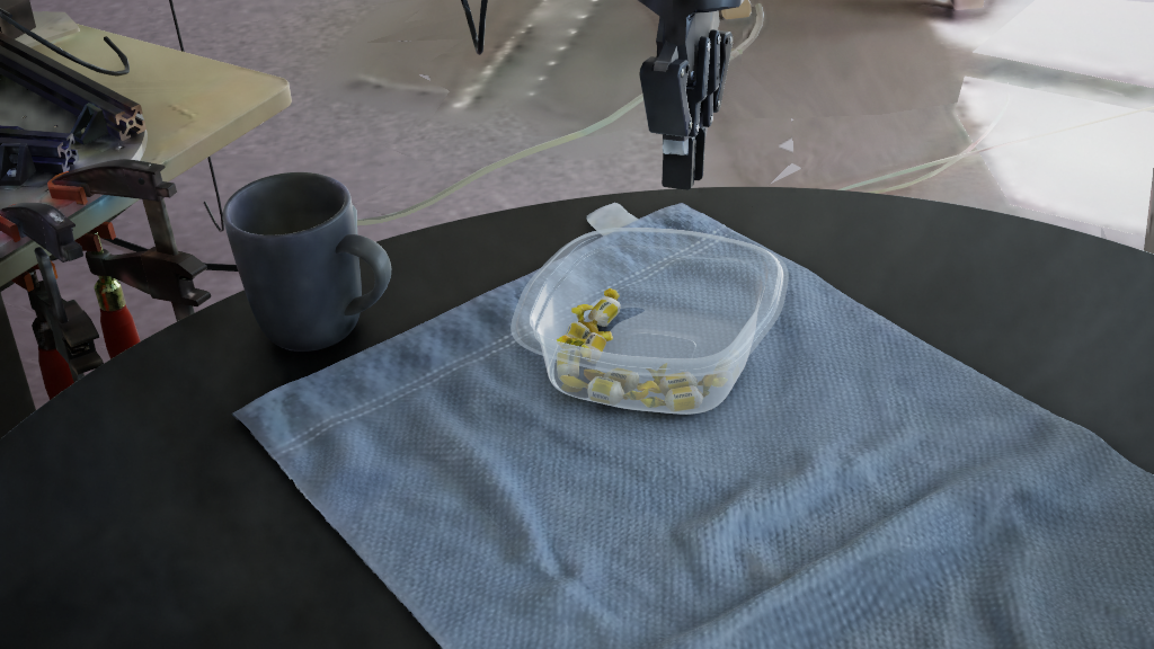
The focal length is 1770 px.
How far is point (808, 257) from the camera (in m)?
1.336
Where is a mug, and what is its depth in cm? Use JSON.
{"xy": [312, 308], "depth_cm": 124.6}
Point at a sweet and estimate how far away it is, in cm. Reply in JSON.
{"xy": [609, 313], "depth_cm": 126.5}
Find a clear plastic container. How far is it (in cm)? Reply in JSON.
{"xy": [677, 332], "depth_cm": 126.0}
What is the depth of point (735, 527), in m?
1.076
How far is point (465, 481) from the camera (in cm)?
113.7
